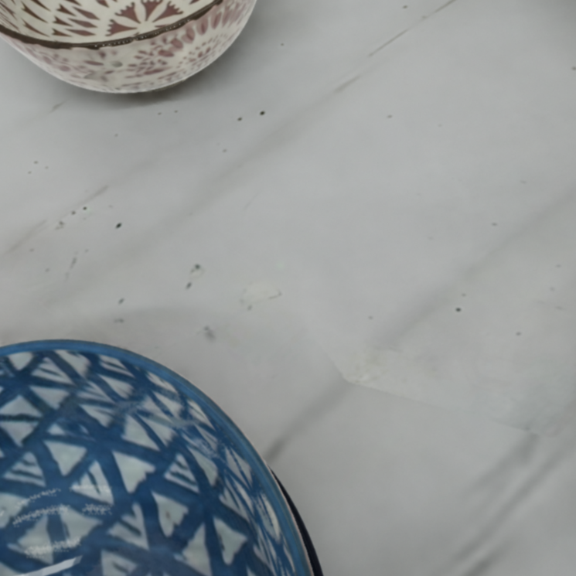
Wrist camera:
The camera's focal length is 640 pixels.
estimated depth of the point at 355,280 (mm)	221
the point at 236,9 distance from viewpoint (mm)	210
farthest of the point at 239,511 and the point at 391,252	point at 391,252
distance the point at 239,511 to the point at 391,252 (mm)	113
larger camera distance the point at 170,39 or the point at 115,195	point at 115,195
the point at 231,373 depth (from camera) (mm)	210
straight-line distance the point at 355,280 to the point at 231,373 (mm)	53
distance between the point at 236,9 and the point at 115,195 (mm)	83
